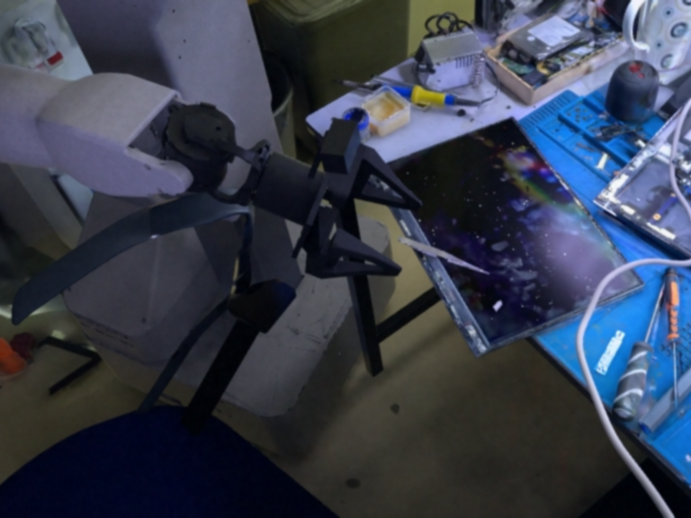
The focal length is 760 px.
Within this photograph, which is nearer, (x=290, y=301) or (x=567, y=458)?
(x=290, y=301)

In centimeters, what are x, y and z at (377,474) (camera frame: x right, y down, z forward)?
(6.6, 44.3, 155.5)

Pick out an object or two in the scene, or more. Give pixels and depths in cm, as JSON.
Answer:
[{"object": "grey bar", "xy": [688, 375], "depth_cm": 77.1}, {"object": "black laptop screen", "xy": [493, 202], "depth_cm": 94.2}, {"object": "clear flux tub", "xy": [392, 104], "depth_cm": 106.3}, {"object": "office chair", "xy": [156, 455], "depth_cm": 120.1}, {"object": "grey striped screwdriver", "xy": [627, 382], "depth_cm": 76.1}, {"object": "black dome gadget", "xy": [632, 106], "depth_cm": 97.7}]

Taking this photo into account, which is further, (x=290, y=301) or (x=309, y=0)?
(x=309, y=0)

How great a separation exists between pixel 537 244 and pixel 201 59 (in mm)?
502

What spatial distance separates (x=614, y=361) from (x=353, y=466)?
2.868 ft

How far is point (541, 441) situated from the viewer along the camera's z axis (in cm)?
155.2

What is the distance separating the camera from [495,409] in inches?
63.20

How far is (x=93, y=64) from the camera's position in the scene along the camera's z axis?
1037mm

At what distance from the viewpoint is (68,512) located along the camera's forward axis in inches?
45.85

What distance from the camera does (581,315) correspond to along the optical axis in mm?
844

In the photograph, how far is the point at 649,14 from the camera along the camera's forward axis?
99.5cm

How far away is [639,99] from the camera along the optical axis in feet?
3.171

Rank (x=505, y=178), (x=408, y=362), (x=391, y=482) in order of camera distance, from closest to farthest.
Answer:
(x=505, y=178), (x=391, y=482), (x=408, y=362)

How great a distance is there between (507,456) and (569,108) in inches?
31.45

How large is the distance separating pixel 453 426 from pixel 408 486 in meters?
0.159

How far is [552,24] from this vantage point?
1.085 meters

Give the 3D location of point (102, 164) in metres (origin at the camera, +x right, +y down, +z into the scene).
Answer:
(-0.233, -0.091, 0.733)
